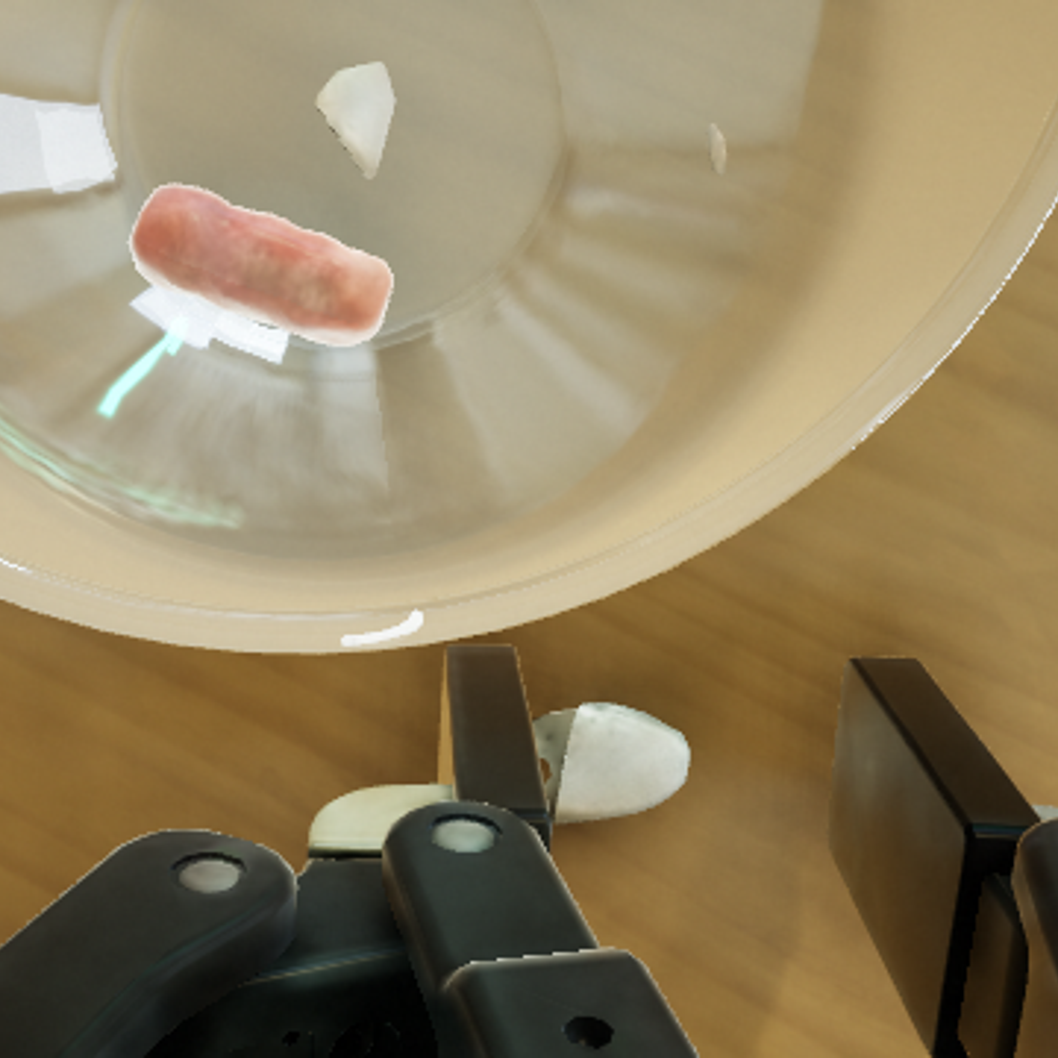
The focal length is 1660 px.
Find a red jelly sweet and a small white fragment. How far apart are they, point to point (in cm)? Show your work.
Red jelly sweet: at (207, 248), depth ~ 15.4 cm
Small white fragment: at (633, 750), depth ~ 17.7 cm
Difference in the image plane ~ 6.6 cm
Depth difference = 17.7 - 15.4 = 2.3 cm
Distance = sqrt(difference in the image plane**2 + depth difference**2) = sqrt(6.6**2 + 2.3**2) = 7.0 cm
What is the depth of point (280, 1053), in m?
0.12
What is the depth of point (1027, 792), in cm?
18.3
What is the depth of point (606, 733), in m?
0.18
